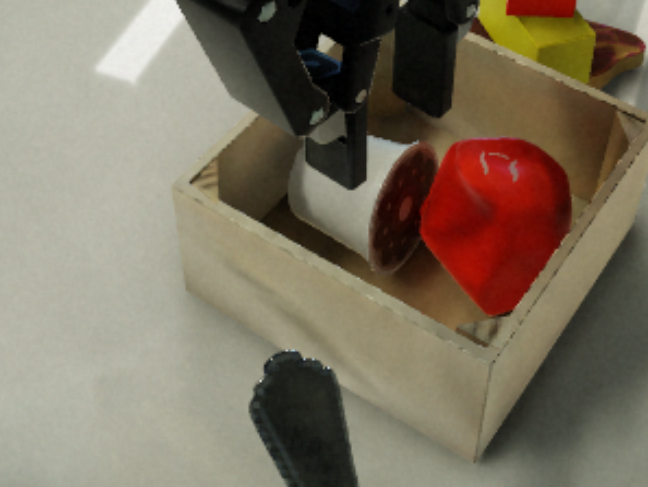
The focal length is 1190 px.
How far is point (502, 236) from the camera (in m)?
0.425
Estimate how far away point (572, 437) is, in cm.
42.5
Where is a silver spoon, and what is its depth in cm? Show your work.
Location: (306, 464)
Edges: (268, 452), (348, 435)
Size in the image = √((348 − 268)² + (452 − 435)²) = 82 px
True size ≈ 2.2 cm
Distance from the camera = focal length × true size / size in the image = 1190 × 2.2 / 82 = 31.9 cm
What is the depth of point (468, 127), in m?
0.512
